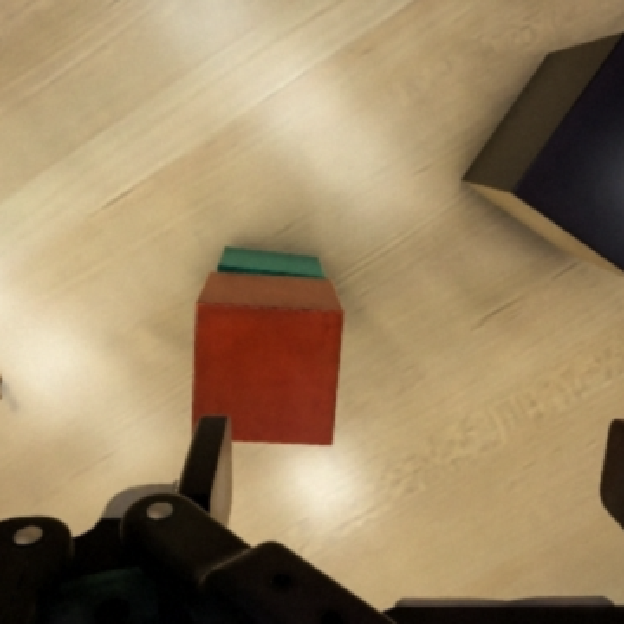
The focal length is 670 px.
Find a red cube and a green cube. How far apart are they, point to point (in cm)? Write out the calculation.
Red cube: at (238, 328), depth ≈ 22.3 cm
Green cube: at (262, 260), depth ≈ 28.8 cm
Difference in the image plane ≈ 2.8 cm
Depth difference = 28.8 - 22.3 = 6.5 cm
Total distance = sqrt(difference in the image plane^2 + depth difference^2) = sqrt(2.8^2 + 6.5^2) = 7.1 cm
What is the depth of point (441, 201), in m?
0.311
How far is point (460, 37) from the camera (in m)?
0.292
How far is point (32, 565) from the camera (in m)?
0.091
